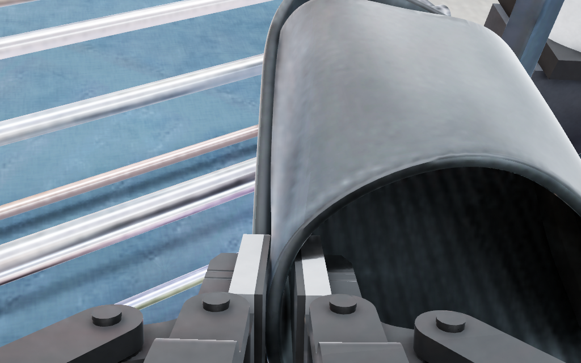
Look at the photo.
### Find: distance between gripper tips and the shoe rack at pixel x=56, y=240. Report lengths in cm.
It's 12.2 centimetres.

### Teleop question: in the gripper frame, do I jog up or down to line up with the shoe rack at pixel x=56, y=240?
It's down in the gripper's frame.

